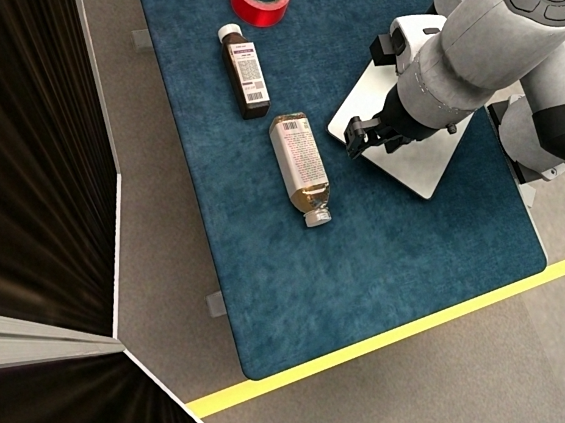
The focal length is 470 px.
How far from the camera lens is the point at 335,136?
809 mm

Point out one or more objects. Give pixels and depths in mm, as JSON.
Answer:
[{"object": "red tape roll", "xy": [275, 8], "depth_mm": 819}, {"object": "dark brown bottle", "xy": [252, 102], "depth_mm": 763}]

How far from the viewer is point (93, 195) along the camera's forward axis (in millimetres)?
873

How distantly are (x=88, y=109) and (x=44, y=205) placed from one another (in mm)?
369

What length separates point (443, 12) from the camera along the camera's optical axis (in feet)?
2.138

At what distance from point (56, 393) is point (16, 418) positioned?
4.40 inches

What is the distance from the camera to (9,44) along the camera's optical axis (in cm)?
38.7

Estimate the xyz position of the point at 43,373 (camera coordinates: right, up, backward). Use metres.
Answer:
(-0.180, -0.122, -0.364)

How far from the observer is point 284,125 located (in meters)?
0.752

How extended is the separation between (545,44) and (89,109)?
2.337 feet

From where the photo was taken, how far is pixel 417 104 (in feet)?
1.601

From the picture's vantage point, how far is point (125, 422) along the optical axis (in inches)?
18.40

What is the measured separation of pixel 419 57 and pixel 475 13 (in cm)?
8.7

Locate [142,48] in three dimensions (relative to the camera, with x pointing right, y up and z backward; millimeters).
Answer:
(-459, 537, -1559)

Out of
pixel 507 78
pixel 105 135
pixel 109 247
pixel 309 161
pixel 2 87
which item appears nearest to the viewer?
pixel 2 87

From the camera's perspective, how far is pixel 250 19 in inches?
33.11

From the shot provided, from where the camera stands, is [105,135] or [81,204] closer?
[81,204]

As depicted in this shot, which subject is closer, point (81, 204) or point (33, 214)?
point (33, 214)
